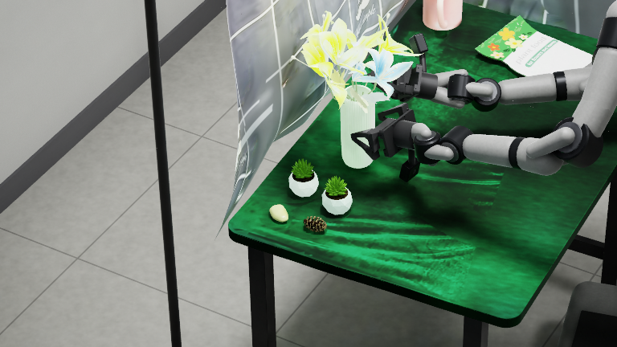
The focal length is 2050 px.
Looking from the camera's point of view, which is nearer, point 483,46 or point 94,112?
point 483,46

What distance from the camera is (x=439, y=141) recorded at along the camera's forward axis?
13.728 feet

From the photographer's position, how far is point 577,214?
14.117ft

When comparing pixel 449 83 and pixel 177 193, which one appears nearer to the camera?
pixel 449 83

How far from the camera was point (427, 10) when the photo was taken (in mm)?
4822

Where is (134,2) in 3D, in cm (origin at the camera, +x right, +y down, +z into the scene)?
(-49.2, -48.3, 579.8)

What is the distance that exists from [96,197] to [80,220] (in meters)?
0.10

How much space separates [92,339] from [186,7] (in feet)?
4.37

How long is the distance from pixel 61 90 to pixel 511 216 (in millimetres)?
1733

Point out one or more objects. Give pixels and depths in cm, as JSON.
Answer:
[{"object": "yellow lily", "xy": [352, 54], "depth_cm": 427.8}, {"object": "blue lily", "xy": [386, 75], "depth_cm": 428.1}, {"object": "potted succulent", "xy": [336, 193], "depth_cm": 428.4}]

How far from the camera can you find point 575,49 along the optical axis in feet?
15.61

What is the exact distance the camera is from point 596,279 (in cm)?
525.3

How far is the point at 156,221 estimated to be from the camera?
5468 mm

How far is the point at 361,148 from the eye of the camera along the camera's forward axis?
14.411 ft

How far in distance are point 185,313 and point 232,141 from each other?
2.355 feet

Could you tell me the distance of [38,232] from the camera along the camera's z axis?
17.846ft

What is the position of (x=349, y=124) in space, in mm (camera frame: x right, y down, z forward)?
(86, -103, 4359)

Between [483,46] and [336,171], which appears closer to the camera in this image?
[336,171]
